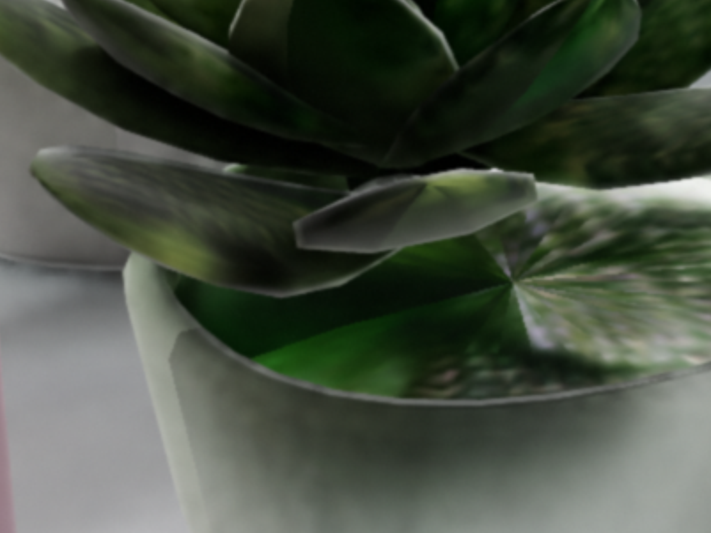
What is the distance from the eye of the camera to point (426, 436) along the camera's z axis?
355 millimetres

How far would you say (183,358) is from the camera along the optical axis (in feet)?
1.210

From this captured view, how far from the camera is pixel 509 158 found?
1.198 feet

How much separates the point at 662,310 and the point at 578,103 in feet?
0.059

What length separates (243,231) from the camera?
0.352m

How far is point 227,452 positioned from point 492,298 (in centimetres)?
2.7

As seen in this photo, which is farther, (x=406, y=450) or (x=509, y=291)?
(x=509, y=291)

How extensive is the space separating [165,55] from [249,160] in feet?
0.062

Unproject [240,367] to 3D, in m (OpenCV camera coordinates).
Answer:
(-0.009, 0.008, 0.364)

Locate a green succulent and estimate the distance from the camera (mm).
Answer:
[623,464], 358 mm

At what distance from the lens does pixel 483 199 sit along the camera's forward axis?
1.122ft

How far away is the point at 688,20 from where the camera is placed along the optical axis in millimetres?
375

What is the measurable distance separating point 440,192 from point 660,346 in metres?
0.039

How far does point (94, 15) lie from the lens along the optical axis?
1.160 ft

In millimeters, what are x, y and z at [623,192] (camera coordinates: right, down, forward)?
(22, -6, 399)

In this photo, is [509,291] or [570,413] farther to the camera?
[509,291]

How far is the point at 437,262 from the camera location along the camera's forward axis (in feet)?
1.270
